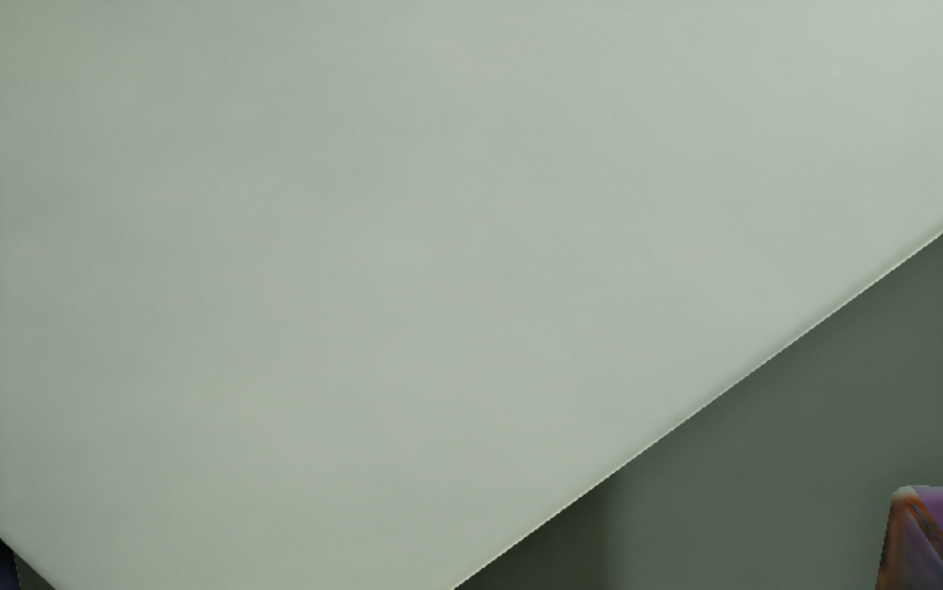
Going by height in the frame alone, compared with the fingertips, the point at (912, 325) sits higher.
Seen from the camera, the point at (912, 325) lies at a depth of 11.8 cm.
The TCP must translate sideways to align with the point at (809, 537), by 4.4 cm to the right.
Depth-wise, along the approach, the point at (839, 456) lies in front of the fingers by 1.9 cm.
